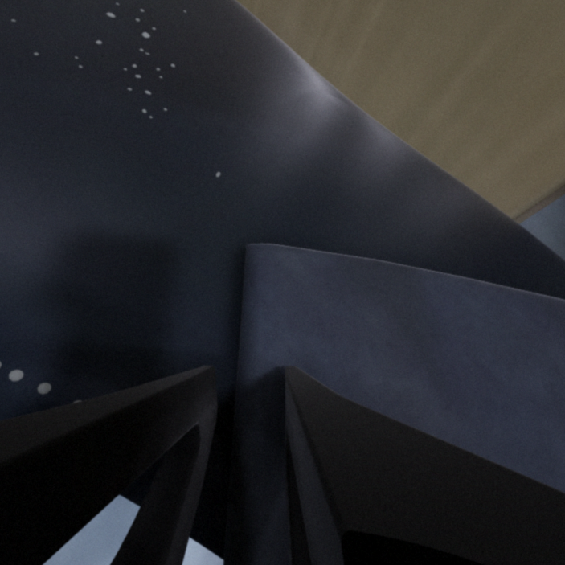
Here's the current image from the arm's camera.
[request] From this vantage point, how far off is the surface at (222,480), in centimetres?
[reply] approx. 7.2 centimetres
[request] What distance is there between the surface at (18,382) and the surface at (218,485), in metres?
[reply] approx. 0.054 metres
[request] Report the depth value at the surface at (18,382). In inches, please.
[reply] approx. 2.6 inches
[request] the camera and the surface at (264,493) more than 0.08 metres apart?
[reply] no
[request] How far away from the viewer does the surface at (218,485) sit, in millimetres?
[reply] approx. 72 millimetres
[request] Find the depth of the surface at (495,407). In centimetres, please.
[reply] approx. 8.9 centimetres
